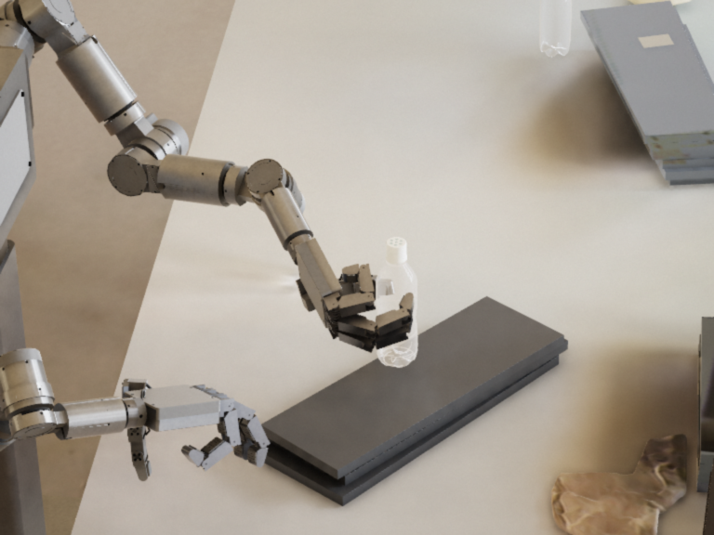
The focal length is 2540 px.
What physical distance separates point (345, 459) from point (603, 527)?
0.39m

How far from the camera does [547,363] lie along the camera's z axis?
156.27 inches

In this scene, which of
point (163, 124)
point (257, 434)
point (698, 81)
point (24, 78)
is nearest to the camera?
point (257, 434)

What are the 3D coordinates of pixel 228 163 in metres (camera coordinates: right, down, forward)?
(-0.202, -0.163, 3.980)

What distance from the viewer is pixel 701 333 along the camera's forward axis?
394.4cm

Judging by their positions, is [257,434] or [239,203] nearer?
[257,434]

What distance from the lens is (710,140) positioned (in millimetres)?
4425

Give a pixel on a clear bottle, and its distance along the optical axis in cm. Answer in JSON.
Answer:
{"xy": [552, 41], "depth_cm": 487.4}

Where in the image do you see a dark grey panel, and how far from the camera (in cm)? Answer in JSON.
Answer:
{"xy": [416, 398], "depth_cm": 383.3}

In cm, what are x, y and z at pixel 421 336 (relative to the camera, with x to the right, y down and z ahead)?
(10.1, 10.9, 397.8)

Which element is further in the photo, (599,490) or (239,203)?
(239,203)

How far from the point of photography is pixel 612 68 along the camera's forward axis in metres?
4.63

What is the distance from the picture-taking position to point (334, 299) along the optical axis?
3752mm

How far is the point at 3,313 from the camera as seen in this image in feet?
12.63

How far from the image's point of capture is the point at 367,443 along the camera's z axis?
3.74 metres

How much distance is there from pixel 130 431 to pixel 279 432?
29.6cm

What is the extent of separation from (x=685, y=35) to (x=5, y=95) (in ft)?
4.99

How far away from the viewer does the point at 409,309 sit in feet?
12.37

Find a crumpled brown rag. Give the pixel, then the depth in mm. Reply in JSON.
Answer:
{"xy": [599, 498], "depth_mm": 3679}

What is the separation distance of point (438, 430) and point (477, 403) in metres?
0.09
